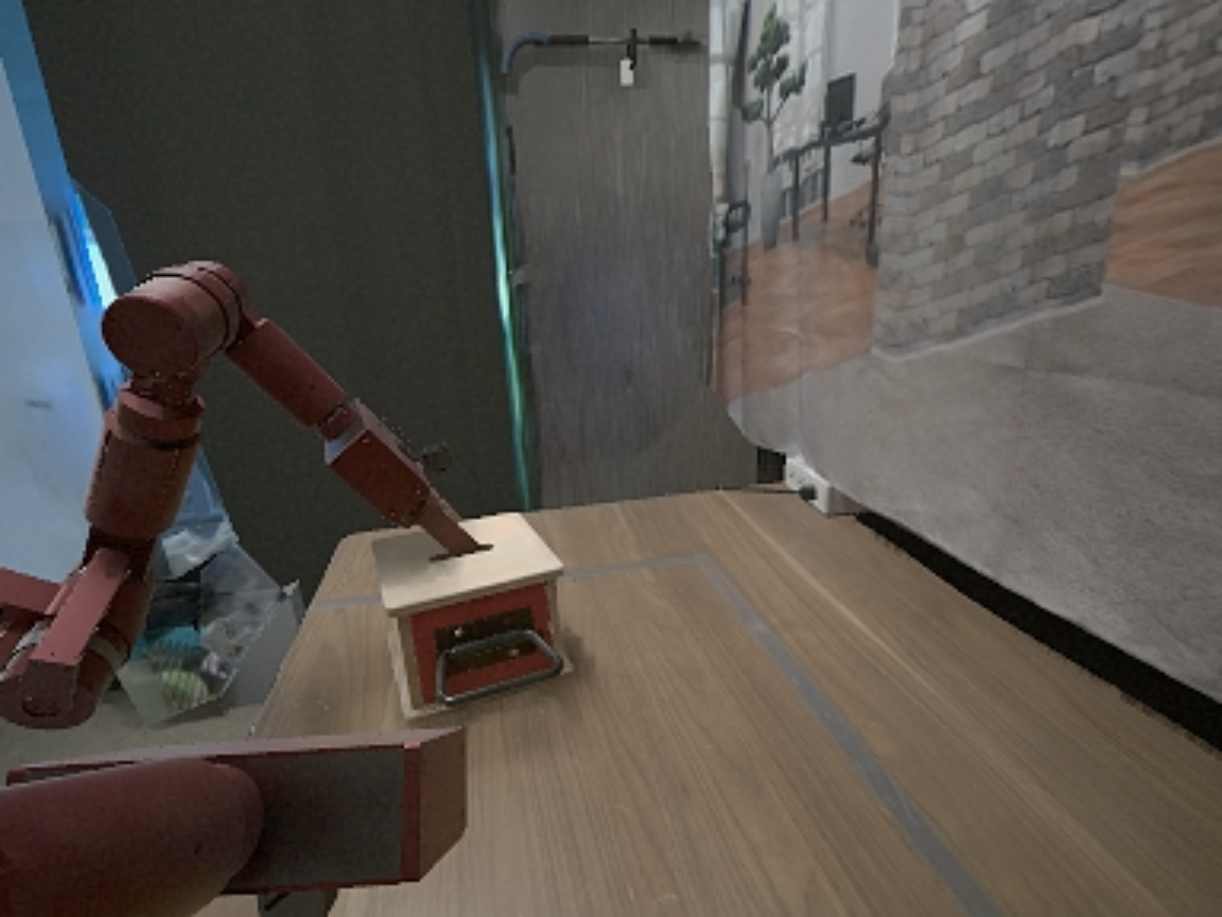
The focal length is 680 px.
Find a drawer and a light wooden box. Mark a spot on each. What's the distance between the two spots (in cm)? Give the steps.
Drawer: at (453, 654), depth ≈ 55.7 cm
Light wooden box: at (501, 558), depth ≈ 60.2 cm
Gap in the image plane ≈ 7.9 cm
Depth gap = 60.2 − 55.7 = 4.5 cm
Total distance = √(gap in the image plane² + depth gap²) = √(7.9² + 4.5²) = 9.1 cm
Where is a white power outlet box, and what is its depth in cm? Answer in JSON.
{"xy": [828, 501], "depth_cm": 92.4}
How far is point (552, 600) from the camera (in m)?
0.592
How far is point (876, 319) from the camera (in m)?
0.776
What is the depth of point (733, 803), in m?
0.466
